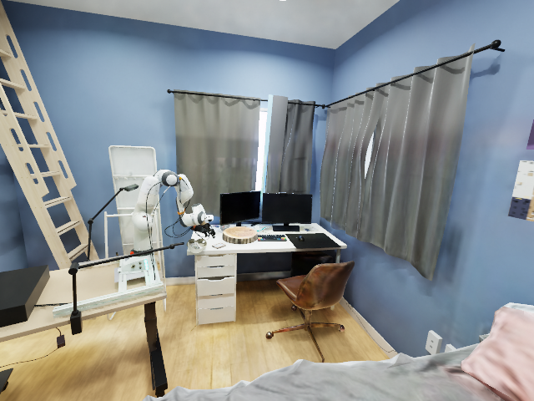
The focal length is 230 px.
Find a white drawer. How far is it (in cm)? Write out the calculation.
Position in the image: (215, 259)
Opposite edges: (197, 261), (234, 259)
Size in pixels = sqrt((234 - 197)**2 + (261 - 259)**2) = 37 px
Physical size ~ 32.1 cm
Distance = focal length * physical size / size in pixels = 230 * 32.1 / 37 = 199.5 cm
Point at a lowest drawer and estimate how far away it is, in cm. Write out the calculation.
Position in the image: (224, 312)
Opposite edges: (198, 316), (233, 313)
Size in pixels = sqrt((233 - 198)**2 + (316 - 313)**2) = 35 px
Physical size ~ 31.7 cm
Distance = focal length * physical size / size in pixels = 230 * 31.7 / 35 = 208.3 cm
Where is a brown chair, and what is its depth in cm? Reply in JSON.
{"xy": [325, 285], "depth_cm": 164.3}
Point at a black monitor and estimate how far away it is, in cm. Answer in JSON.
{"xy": [245, 201], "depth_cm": 255.0}
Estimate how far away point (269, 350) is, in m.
1.917
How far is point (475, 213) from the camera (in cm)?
129.5
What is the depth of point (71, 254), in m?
2.141
